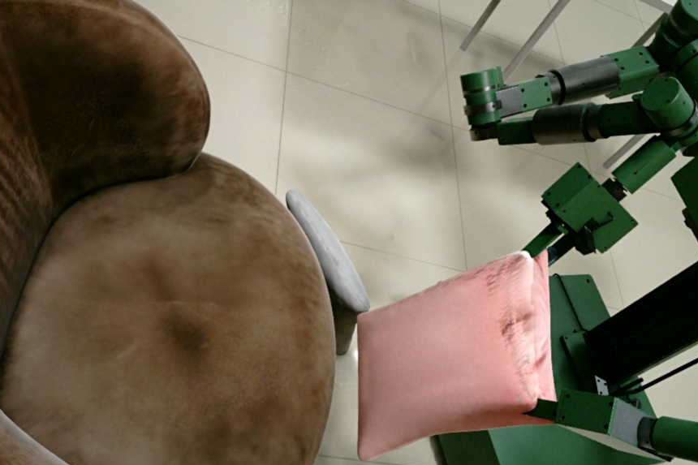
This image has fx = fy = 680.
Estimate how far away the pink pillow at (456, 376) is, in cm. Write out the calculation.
Real size ~ 23.8 cm
Edges: (439, 283), (467, 431)
Size in pixels = sqrt((467 - 439)**2 + (431 - 283)**2) = 151 px
Depth = focal length * real size / size in pixels = 680 * 23.8 / 151 = 107.2 cm
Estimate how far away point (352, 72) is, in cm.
225.3
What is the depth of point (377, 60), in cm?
234.3
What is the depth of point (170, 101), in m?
1.121
